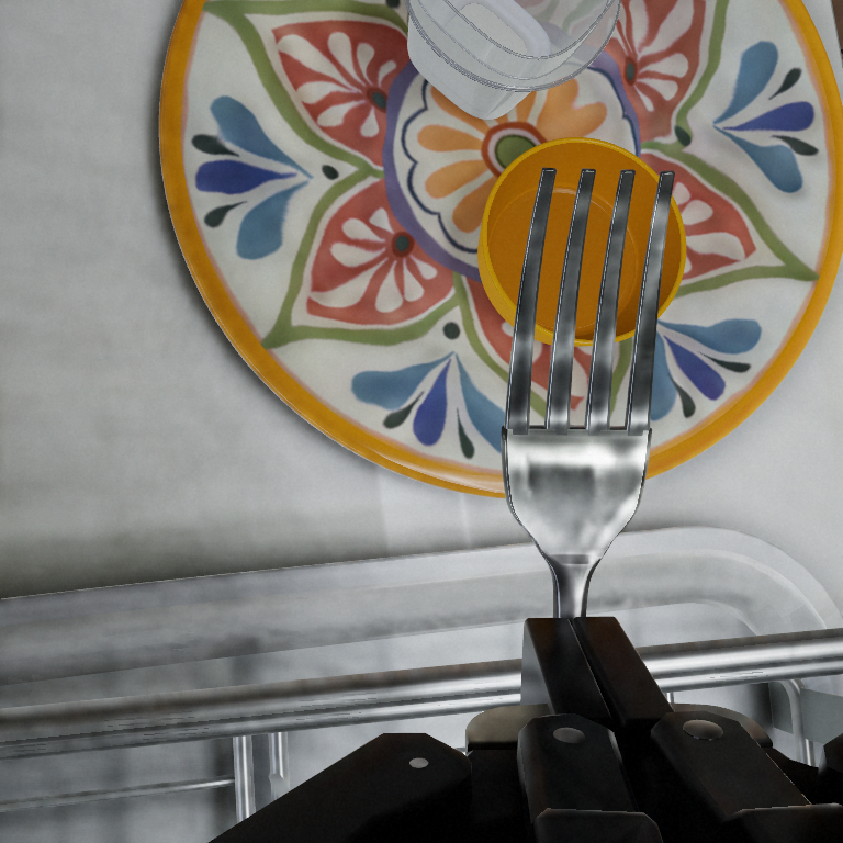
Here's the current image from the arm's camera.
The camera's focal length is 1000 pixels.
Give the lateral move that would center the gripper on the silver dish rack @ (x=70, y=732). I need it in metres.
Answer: 0.097 meters to the left
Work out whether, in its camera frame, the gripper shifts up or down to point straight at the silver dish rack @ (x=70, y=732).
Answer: Down
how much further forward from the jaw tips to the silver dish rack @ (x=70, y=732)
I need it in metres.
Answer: 0.046 meters
